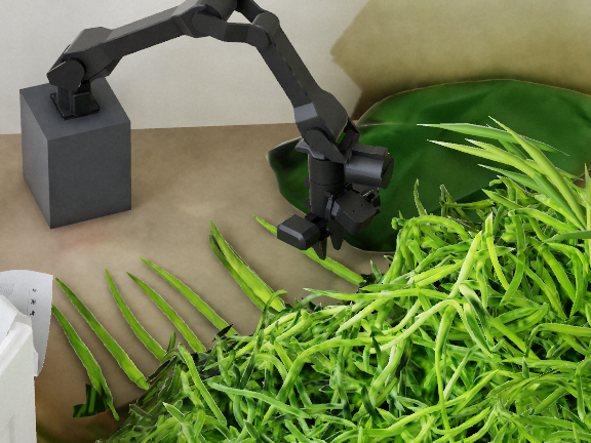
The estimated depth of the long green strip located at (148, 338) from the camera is 4.17 m.
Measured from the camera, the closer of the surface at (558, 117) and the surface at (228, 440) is the surface at (228, 440).
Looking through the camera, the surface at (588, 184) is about 3.26 m away.
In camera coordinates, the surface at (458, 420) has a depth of 3.70 m.
